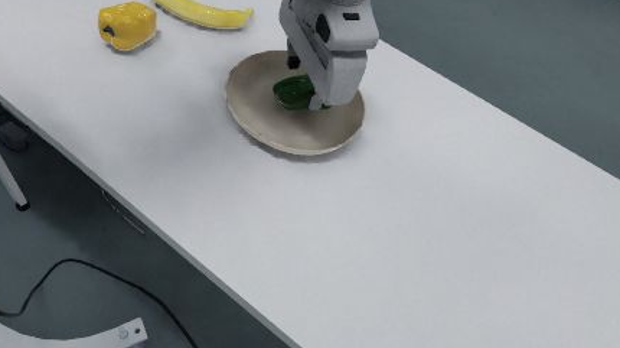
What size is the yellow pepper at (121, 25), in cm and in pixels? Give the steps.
Actual span ≈ 9.0 cm
Edges: (98, 25), (156, 25)
Span in pixels = 156 - 98 = 58 px
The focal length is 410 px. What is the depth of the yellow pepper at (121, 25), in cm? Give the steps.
Depth = focal length · actual span / span in pixels = 410 · 9.0 / 58 = 63.6 cm
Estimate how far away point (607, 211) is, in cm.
66.9
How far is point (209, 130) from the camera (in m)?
0.607
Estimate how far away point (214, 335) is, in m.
1.209
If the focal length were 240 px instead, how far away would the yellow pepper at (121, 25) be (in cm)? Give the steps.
Depth = focal length · actual span / span in pixels = 240 · 9.0 / 58 = 37.2 cm
